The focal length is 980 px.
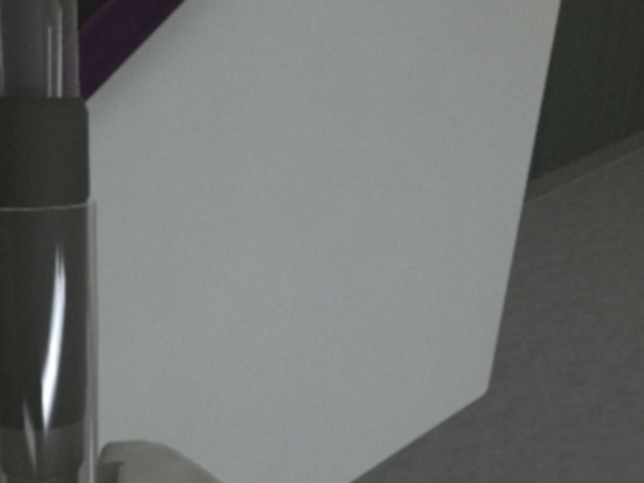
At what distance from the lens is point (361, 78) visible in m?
0.371

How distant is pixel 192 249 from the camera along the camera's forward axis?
332 millimetres

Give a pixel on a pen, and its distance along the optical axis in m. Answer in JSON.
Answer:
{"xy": [39, 170], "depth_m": 0.076}

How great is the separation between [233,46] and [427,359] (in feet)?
0.740

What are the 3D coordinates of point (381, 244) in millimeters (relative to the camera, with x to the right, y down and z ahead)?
(25, 1, 420)

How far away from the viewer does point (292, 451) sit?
0.425 metres

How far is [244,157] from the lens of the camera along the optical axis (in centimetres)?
33.7

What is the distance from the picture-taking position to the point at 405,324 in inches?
18.11

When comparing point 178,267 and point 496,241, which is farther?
point 496,241

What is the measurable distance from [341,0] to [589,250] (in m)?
1.567

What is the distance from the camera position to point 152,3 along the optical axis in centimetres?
26.6

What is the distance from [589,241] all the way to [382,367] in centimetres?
149.0

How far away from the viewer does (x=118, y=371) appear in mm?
325

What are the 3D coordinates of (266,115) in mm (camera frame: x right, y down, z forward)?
(-19, -43, 338)

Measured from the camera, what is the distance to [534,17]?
450 mm

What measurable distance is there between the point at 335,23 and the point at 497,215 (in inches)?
6.88
